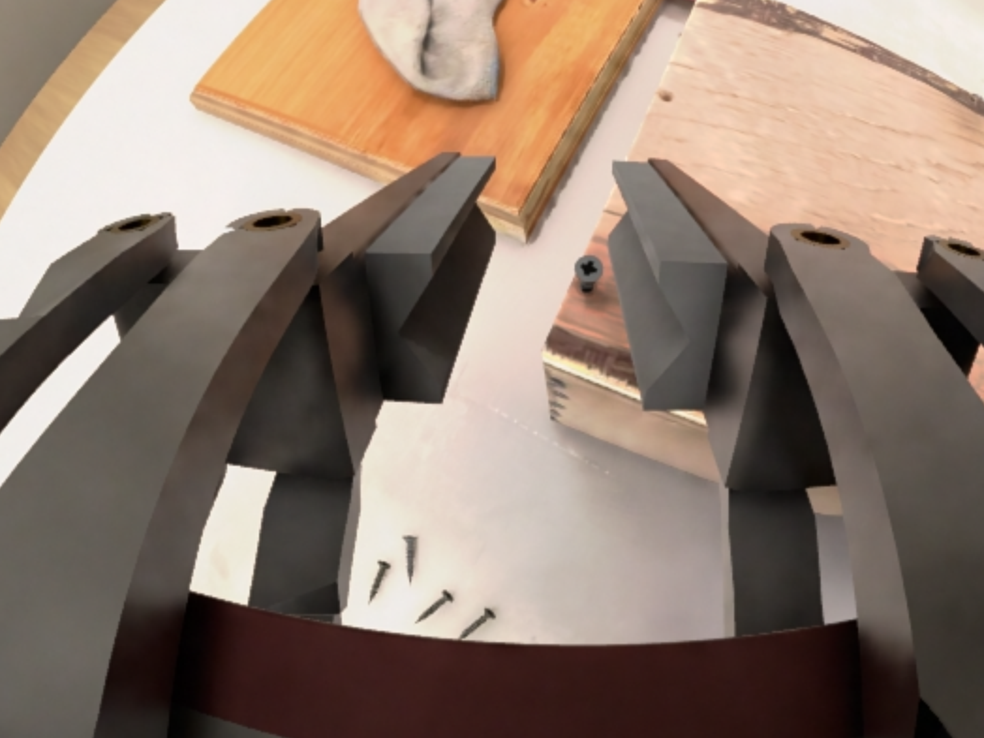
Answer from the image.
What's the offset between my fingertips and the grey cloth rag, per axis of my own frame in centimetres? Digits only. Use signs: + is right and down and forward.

[-9, -6, 26]

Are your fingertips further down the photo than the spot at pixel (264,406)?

no

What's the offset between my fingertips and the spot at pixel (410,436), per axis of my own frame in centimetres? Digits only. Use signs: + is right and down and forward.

[-8, 15, 11]

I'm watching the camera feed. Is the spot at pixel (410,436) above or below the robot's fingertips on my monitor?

below

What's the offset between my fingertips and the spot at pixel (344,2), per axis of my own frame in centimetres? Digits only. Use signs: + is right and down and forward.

[-16, -9, 30]

